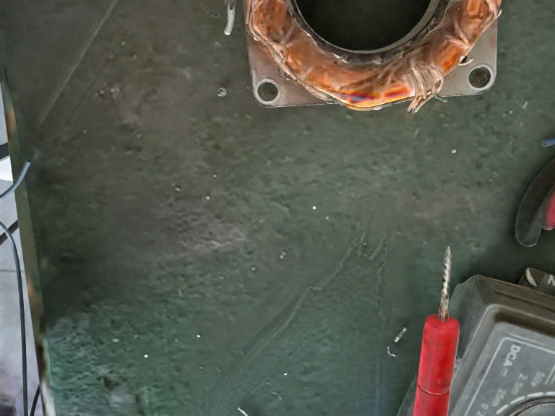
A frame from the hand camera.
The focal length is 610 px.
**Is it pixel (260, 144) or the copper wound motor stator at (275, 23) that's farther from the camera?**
Pixel (260, 144).

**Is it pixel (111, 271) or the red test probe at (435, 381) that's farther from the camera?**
Pixel (111, 271).

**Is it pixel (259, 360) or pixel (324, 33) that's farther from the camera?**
Pixel (259, 360).

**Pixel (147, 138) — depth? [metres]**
Roughly 0.233 metres.

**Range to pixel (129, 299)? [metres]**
Roughly 0.257 metres.

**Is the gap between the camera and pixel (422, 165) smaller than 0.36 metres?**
Yes.

